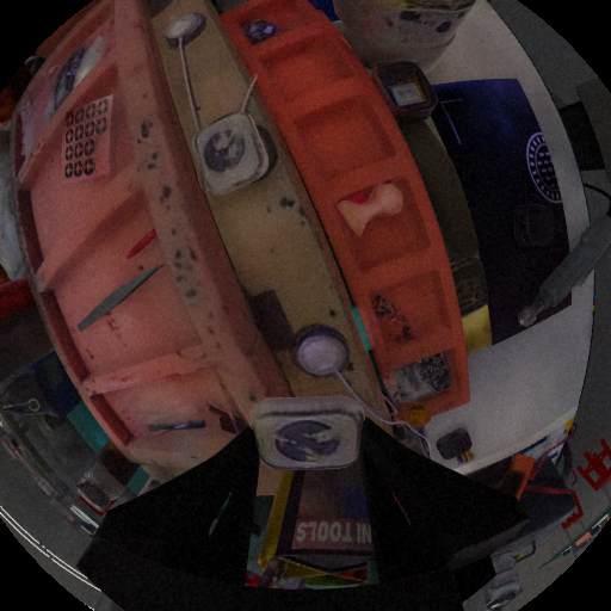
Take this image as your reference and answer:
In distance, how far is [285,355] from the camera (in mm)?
174

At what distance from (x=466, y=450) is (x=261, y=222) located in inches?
14.01

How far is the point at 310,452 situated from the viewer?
96 millimetres

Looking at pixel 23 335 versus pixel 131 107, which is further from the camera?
pixel 23 335

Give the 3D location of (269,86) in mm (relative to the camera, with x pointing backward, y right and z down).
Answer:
(-148, -29, -172)

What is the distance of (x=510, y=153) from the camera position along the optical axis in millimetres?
155

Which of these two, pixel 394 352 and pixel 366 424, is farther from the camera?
pixel 394 352

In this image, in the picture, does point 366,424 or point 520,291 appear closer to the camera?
point 366,424

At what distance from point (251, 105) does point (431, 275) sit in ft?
0.615

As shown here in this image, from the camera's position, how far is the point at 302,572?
0.358 ft

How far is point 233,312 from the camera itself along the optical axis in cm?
13.6

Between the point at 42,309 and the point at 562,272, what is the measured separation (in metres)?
0.518

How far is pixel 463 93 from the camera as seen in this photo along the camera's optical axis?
0.472 ft

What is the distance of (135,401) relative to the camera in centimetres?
19.1

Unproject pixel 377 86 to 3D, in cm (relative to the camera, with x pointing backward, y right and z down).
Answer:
(-13.5, 5.3, -16.2)

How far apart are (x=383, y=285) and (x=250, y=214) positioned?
111mm

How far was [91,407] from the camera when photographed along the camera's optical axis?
7.37 inches
